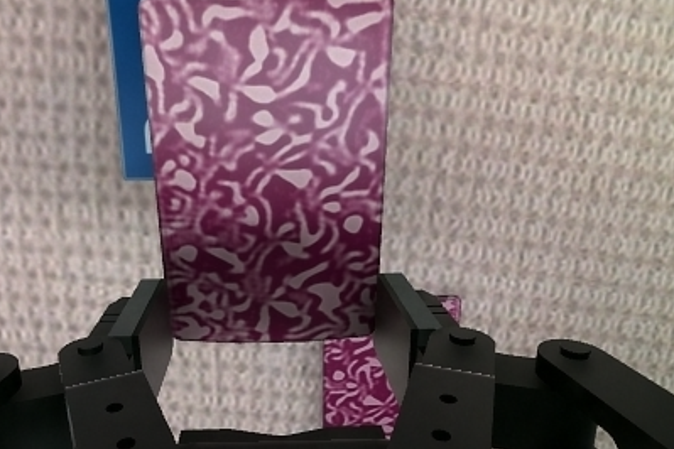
| hand lateral shift for the spot at pixel (x=558, y=105) (metres) | right 0.111 |
| the spot at pixel (x=130, y=243) lateral displacement relative to the gripper (metres) | left 0.056 |
| the spot at pixel (x=669, y=103) sideways distance from gripper (metres) | right 0.153 |
| approach-axis distance from the gripper tips to the spot at pixel (x=558, y=105) (metres) | 0.081 |
